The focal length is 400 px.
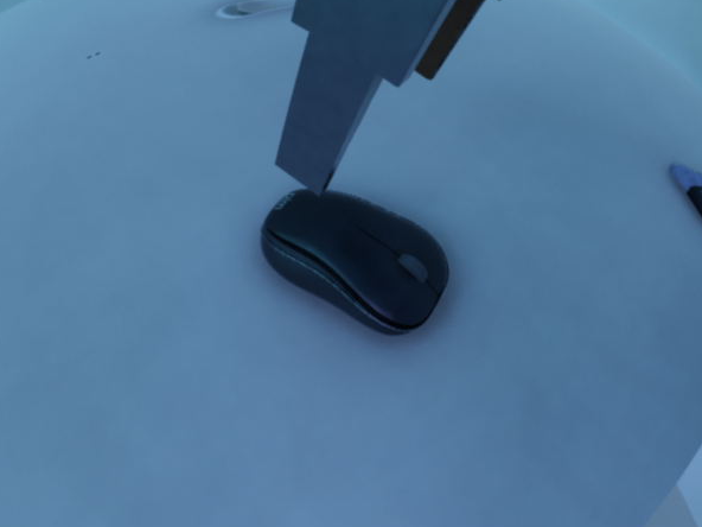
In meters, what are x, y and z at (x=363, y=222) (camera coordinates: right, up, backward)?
(0.006, 0.019, -0.189)

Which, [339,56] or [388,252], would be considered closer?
[339,56]

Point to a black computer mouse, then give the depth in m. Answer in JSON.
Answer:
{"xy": [305, 237], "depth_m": 0.185}

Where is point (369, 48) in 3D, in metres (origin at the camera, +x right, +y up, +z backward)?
(0.004, 0.039, -0.067)

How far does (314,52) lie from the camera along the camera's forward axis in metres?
0.07

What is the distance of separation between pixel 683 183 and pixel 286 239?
1.200ft

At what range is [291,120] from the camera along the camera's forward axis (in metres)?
0.09

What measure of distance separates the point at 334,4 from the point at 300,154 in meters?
0.04

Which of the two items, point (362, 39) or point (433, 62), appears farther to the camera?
point (433, 62)

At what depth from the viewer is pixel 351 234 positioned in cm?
18.5

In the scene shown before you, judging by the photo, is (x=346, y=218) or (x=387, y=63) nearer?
(x=387, y=63)

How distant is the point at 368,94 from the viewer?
0.253ft

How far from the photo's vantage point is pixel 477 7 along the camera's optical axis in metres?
0.12

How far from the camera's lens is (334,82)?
0.254ft

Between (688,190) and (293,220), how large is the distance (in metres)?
0.36

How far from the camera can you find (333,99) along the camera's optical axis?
0.267 feet

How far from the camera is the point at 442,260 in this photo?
0.657 ft
